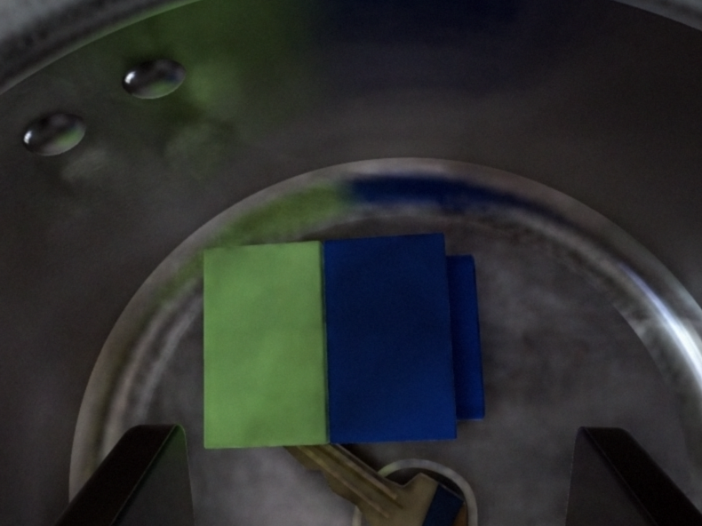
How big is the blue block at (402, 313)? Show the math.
Physical size ~ 3.1 cm
Opposite edges: (400, 235), (407, 441)
Apparent size = sqrt((407 - 400)**2 + (441 - 235)**2) = 206 px
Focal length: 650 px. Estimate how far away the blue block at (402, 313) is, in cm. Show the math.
Distance = focal length * physical size / apparent size = 650 * 3.1 / 206 = 9.8 cm
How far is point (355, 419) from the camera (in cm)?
9.7
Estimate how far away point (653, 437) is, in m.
0.128
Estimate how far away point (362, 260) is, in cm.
10.1
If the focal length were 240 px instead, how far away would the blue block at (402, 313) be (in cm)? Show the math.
Distance = focal length * physical size / apparent size = 240 * 3.1 / 206 = 3.6 cm
